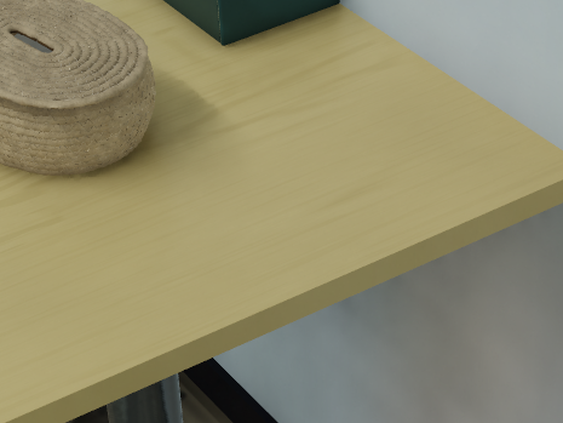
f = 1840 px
Compute the depth of the spot at (62, 301) in camera coordinates.
=> Approximately 4.8 feet.
is the spot at (6, 399) more distant from the lens than the spot at (243, 102)
=> no
What's the spatial distance between the spot at (320, 293) and the spot at (243, 102)?
=> My estimate is 1.0 feet.
Quick check: how far is the spot at (320, 69) from the spot at (49, 173)?
=> It comes to 1.0 feet.
How much distance separates the camera from the spot at (320, 69)?
=> The depth is 5.7 feet.
Distance of the spot at (333, 127) from the lens?
=> That's 5.4 feet.
